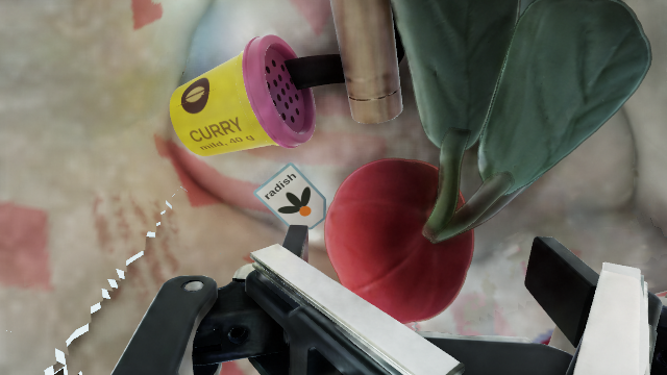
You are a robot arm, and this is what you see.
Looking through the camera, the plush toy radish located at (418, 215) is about 19.0 cm away.
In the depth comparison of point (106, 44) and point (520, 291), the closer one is point (106, 44).
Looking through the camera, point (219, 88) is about 17.4 cm away.
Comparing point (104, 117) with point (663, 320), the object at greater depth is point (104, 117).
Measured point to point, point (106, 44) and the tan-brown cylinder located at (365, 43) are 10.0 cm apart.
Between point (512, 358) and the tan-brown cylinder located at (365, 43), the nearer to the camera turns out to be point (512, 358).
